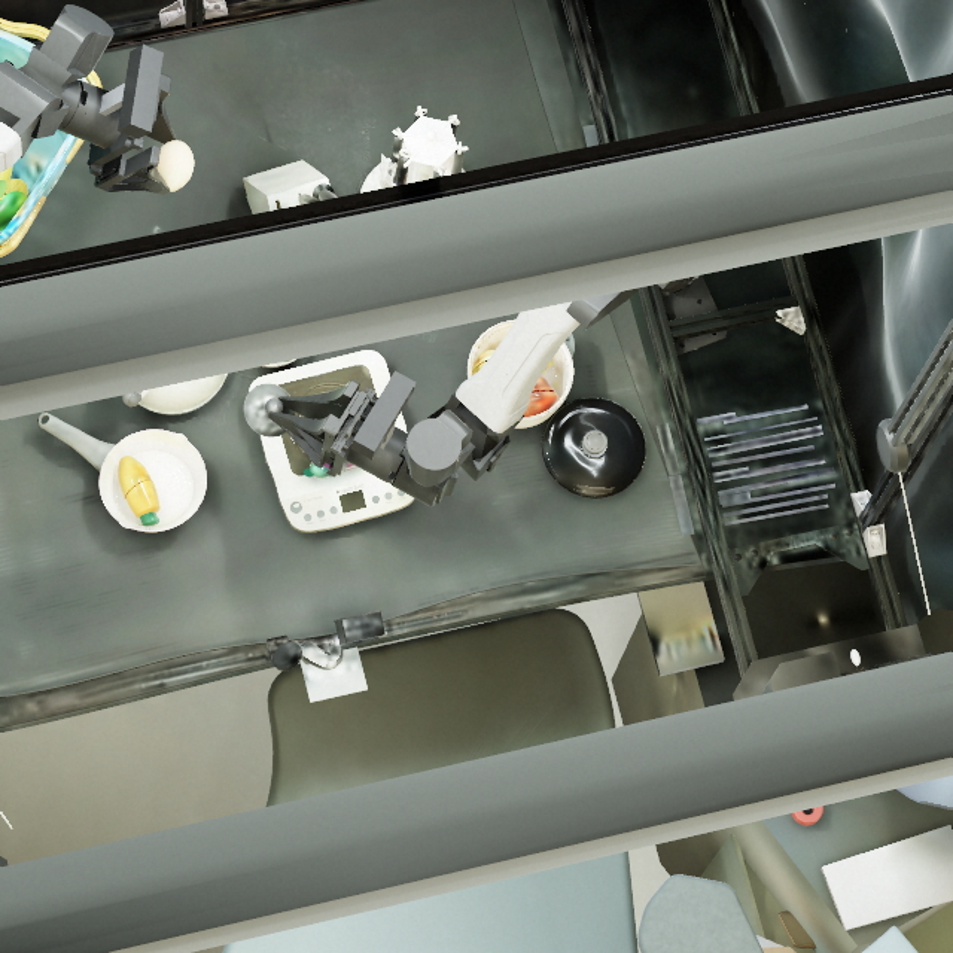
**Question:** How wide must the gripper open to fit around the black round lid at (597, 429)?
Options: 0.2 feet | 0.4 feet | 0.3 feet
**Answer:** 0.4 feet

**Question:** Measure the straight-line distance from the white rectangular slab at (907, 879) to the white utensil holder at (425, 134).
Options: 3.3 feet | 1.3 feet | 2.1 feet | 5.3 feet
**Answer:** 3.3 feet

